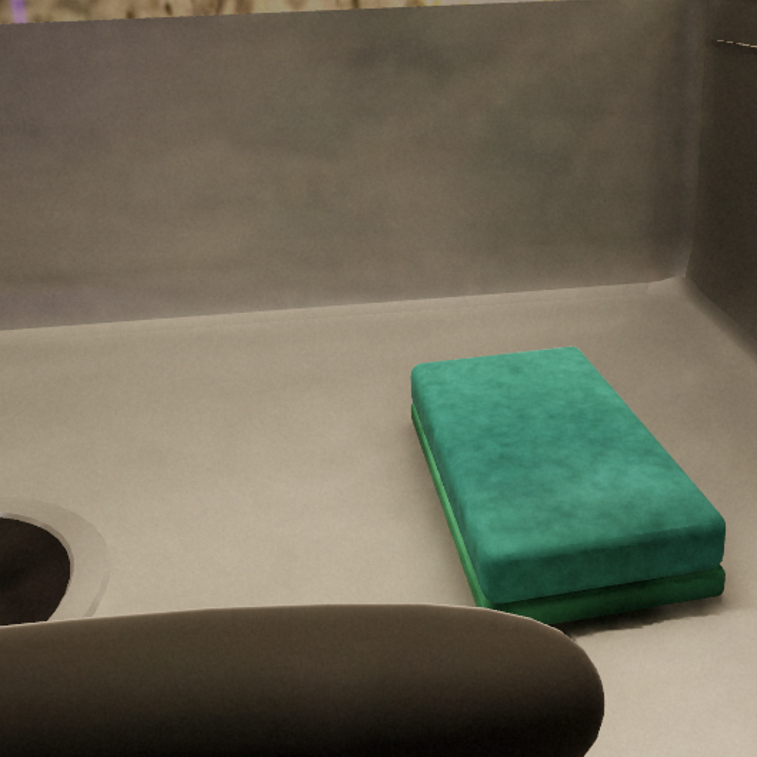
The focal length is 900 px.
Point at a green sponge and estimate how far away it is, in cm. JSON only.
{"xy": [584, 466], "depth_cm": 22.6}
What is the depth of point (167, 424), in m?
0.301
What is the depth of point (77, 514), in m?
0.249
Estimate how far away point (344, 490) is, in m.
0.259
